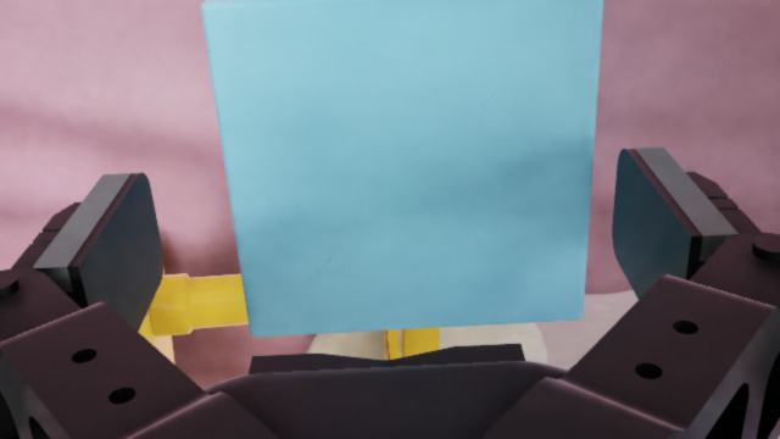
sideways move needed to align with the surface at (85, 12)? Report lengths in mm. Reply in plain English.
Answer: 76 millimeters left, approximately.
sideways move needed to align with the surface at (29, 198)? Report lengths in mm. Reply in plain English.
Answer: 101 millimeters left, approximately.
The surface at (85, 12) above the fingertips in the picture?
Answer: Yes.
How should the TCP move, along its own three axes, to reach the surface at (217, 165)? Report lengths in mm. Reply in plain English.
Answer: It's 47 millimeters left, 23 millimeters down and 72 millimeters forward in the gripper's frame.
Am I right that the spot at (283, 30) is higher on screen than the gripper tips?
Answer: Yes.
